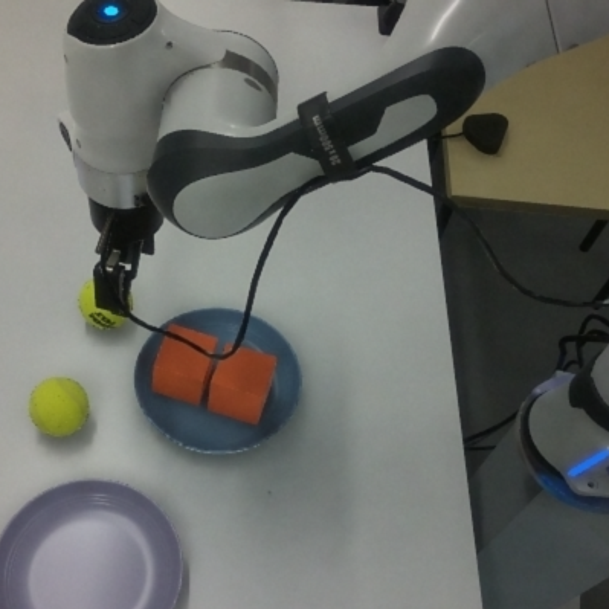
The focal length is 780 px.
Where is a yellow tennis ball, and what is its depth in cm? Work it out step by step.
Position in the image: (64, 412)
Edges: (29, 406), (89, 406)
Size in pixels = 89 − 29 = 60 px
Physical size ≈ 6.7 cm
Distance = focal length × physical size ÷ size in pixels = 780 × 6.7 ÷ 60 = 87.1 cm
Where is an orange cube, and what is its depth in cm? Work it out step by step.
Position in the image: (244, 368)
Edges: (230, 416), (251, 349)
Size in pixels = √((251 − 230)² + (416 − 349)²) = 70 px
Physical size ≈ 8.4 cm
Distance = focal length × physical size ÷ size in pixels = 780 × 8.4 ÷ 70 = 93.6 cm
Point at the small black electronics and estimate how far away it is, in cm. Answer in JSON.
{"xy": [487, 136], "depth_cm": 126.3}
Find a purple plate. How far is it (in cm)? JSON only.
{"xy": [84, 588], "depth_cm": 81.6}
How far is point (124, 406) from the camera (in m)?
0.936
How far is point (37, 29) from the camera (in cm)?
129.3
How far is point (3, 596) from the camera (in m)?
0.798
